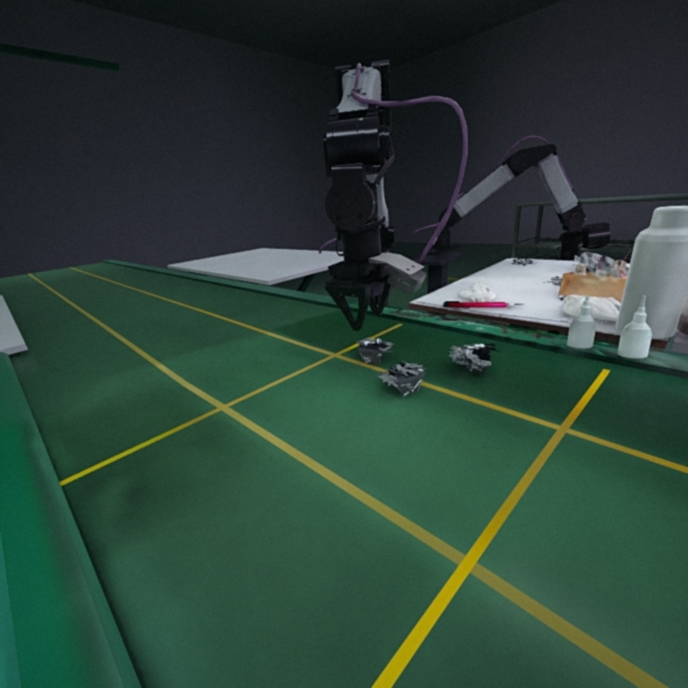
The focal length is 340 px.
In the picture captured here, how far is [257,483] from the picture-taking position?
13.48 inches

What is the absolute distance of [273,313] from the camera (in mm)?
883

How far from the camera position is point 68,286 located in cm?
157.4

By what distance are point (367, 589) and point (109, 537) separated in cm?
22.6

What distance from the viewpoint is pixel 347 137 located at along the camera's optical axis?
438 millimetres

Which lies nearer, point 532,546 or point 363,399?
point 532,546

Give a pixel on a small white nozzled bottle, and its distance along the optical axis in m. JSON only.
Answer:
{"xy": [641, 336], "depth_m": 0.476}

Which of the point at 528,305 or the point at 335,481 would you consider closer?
the point at 335,481

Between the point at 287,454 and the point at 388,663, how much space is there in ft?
0.683

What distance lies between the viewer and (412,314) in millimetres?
751

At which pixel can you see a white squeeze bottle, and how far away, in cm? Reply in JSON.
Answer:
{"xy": [579, 331], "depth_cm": 52.3}

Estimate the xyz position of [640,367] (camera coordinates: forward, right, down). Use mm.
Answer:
(480, 412, 33)

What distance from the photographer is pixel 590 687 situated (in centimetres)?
18.4

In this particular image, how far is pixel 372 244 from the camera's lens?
0.492 metres

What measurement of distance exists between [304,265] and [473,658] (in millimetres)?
1319

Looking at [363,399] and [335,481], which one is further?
[363,399]

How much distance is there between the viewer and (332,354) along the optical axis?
24.28 inches

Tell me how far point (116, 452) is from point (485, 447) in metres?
0.421

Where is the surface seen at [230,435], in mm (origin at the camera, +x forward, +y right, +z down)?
(419, -138, 112)
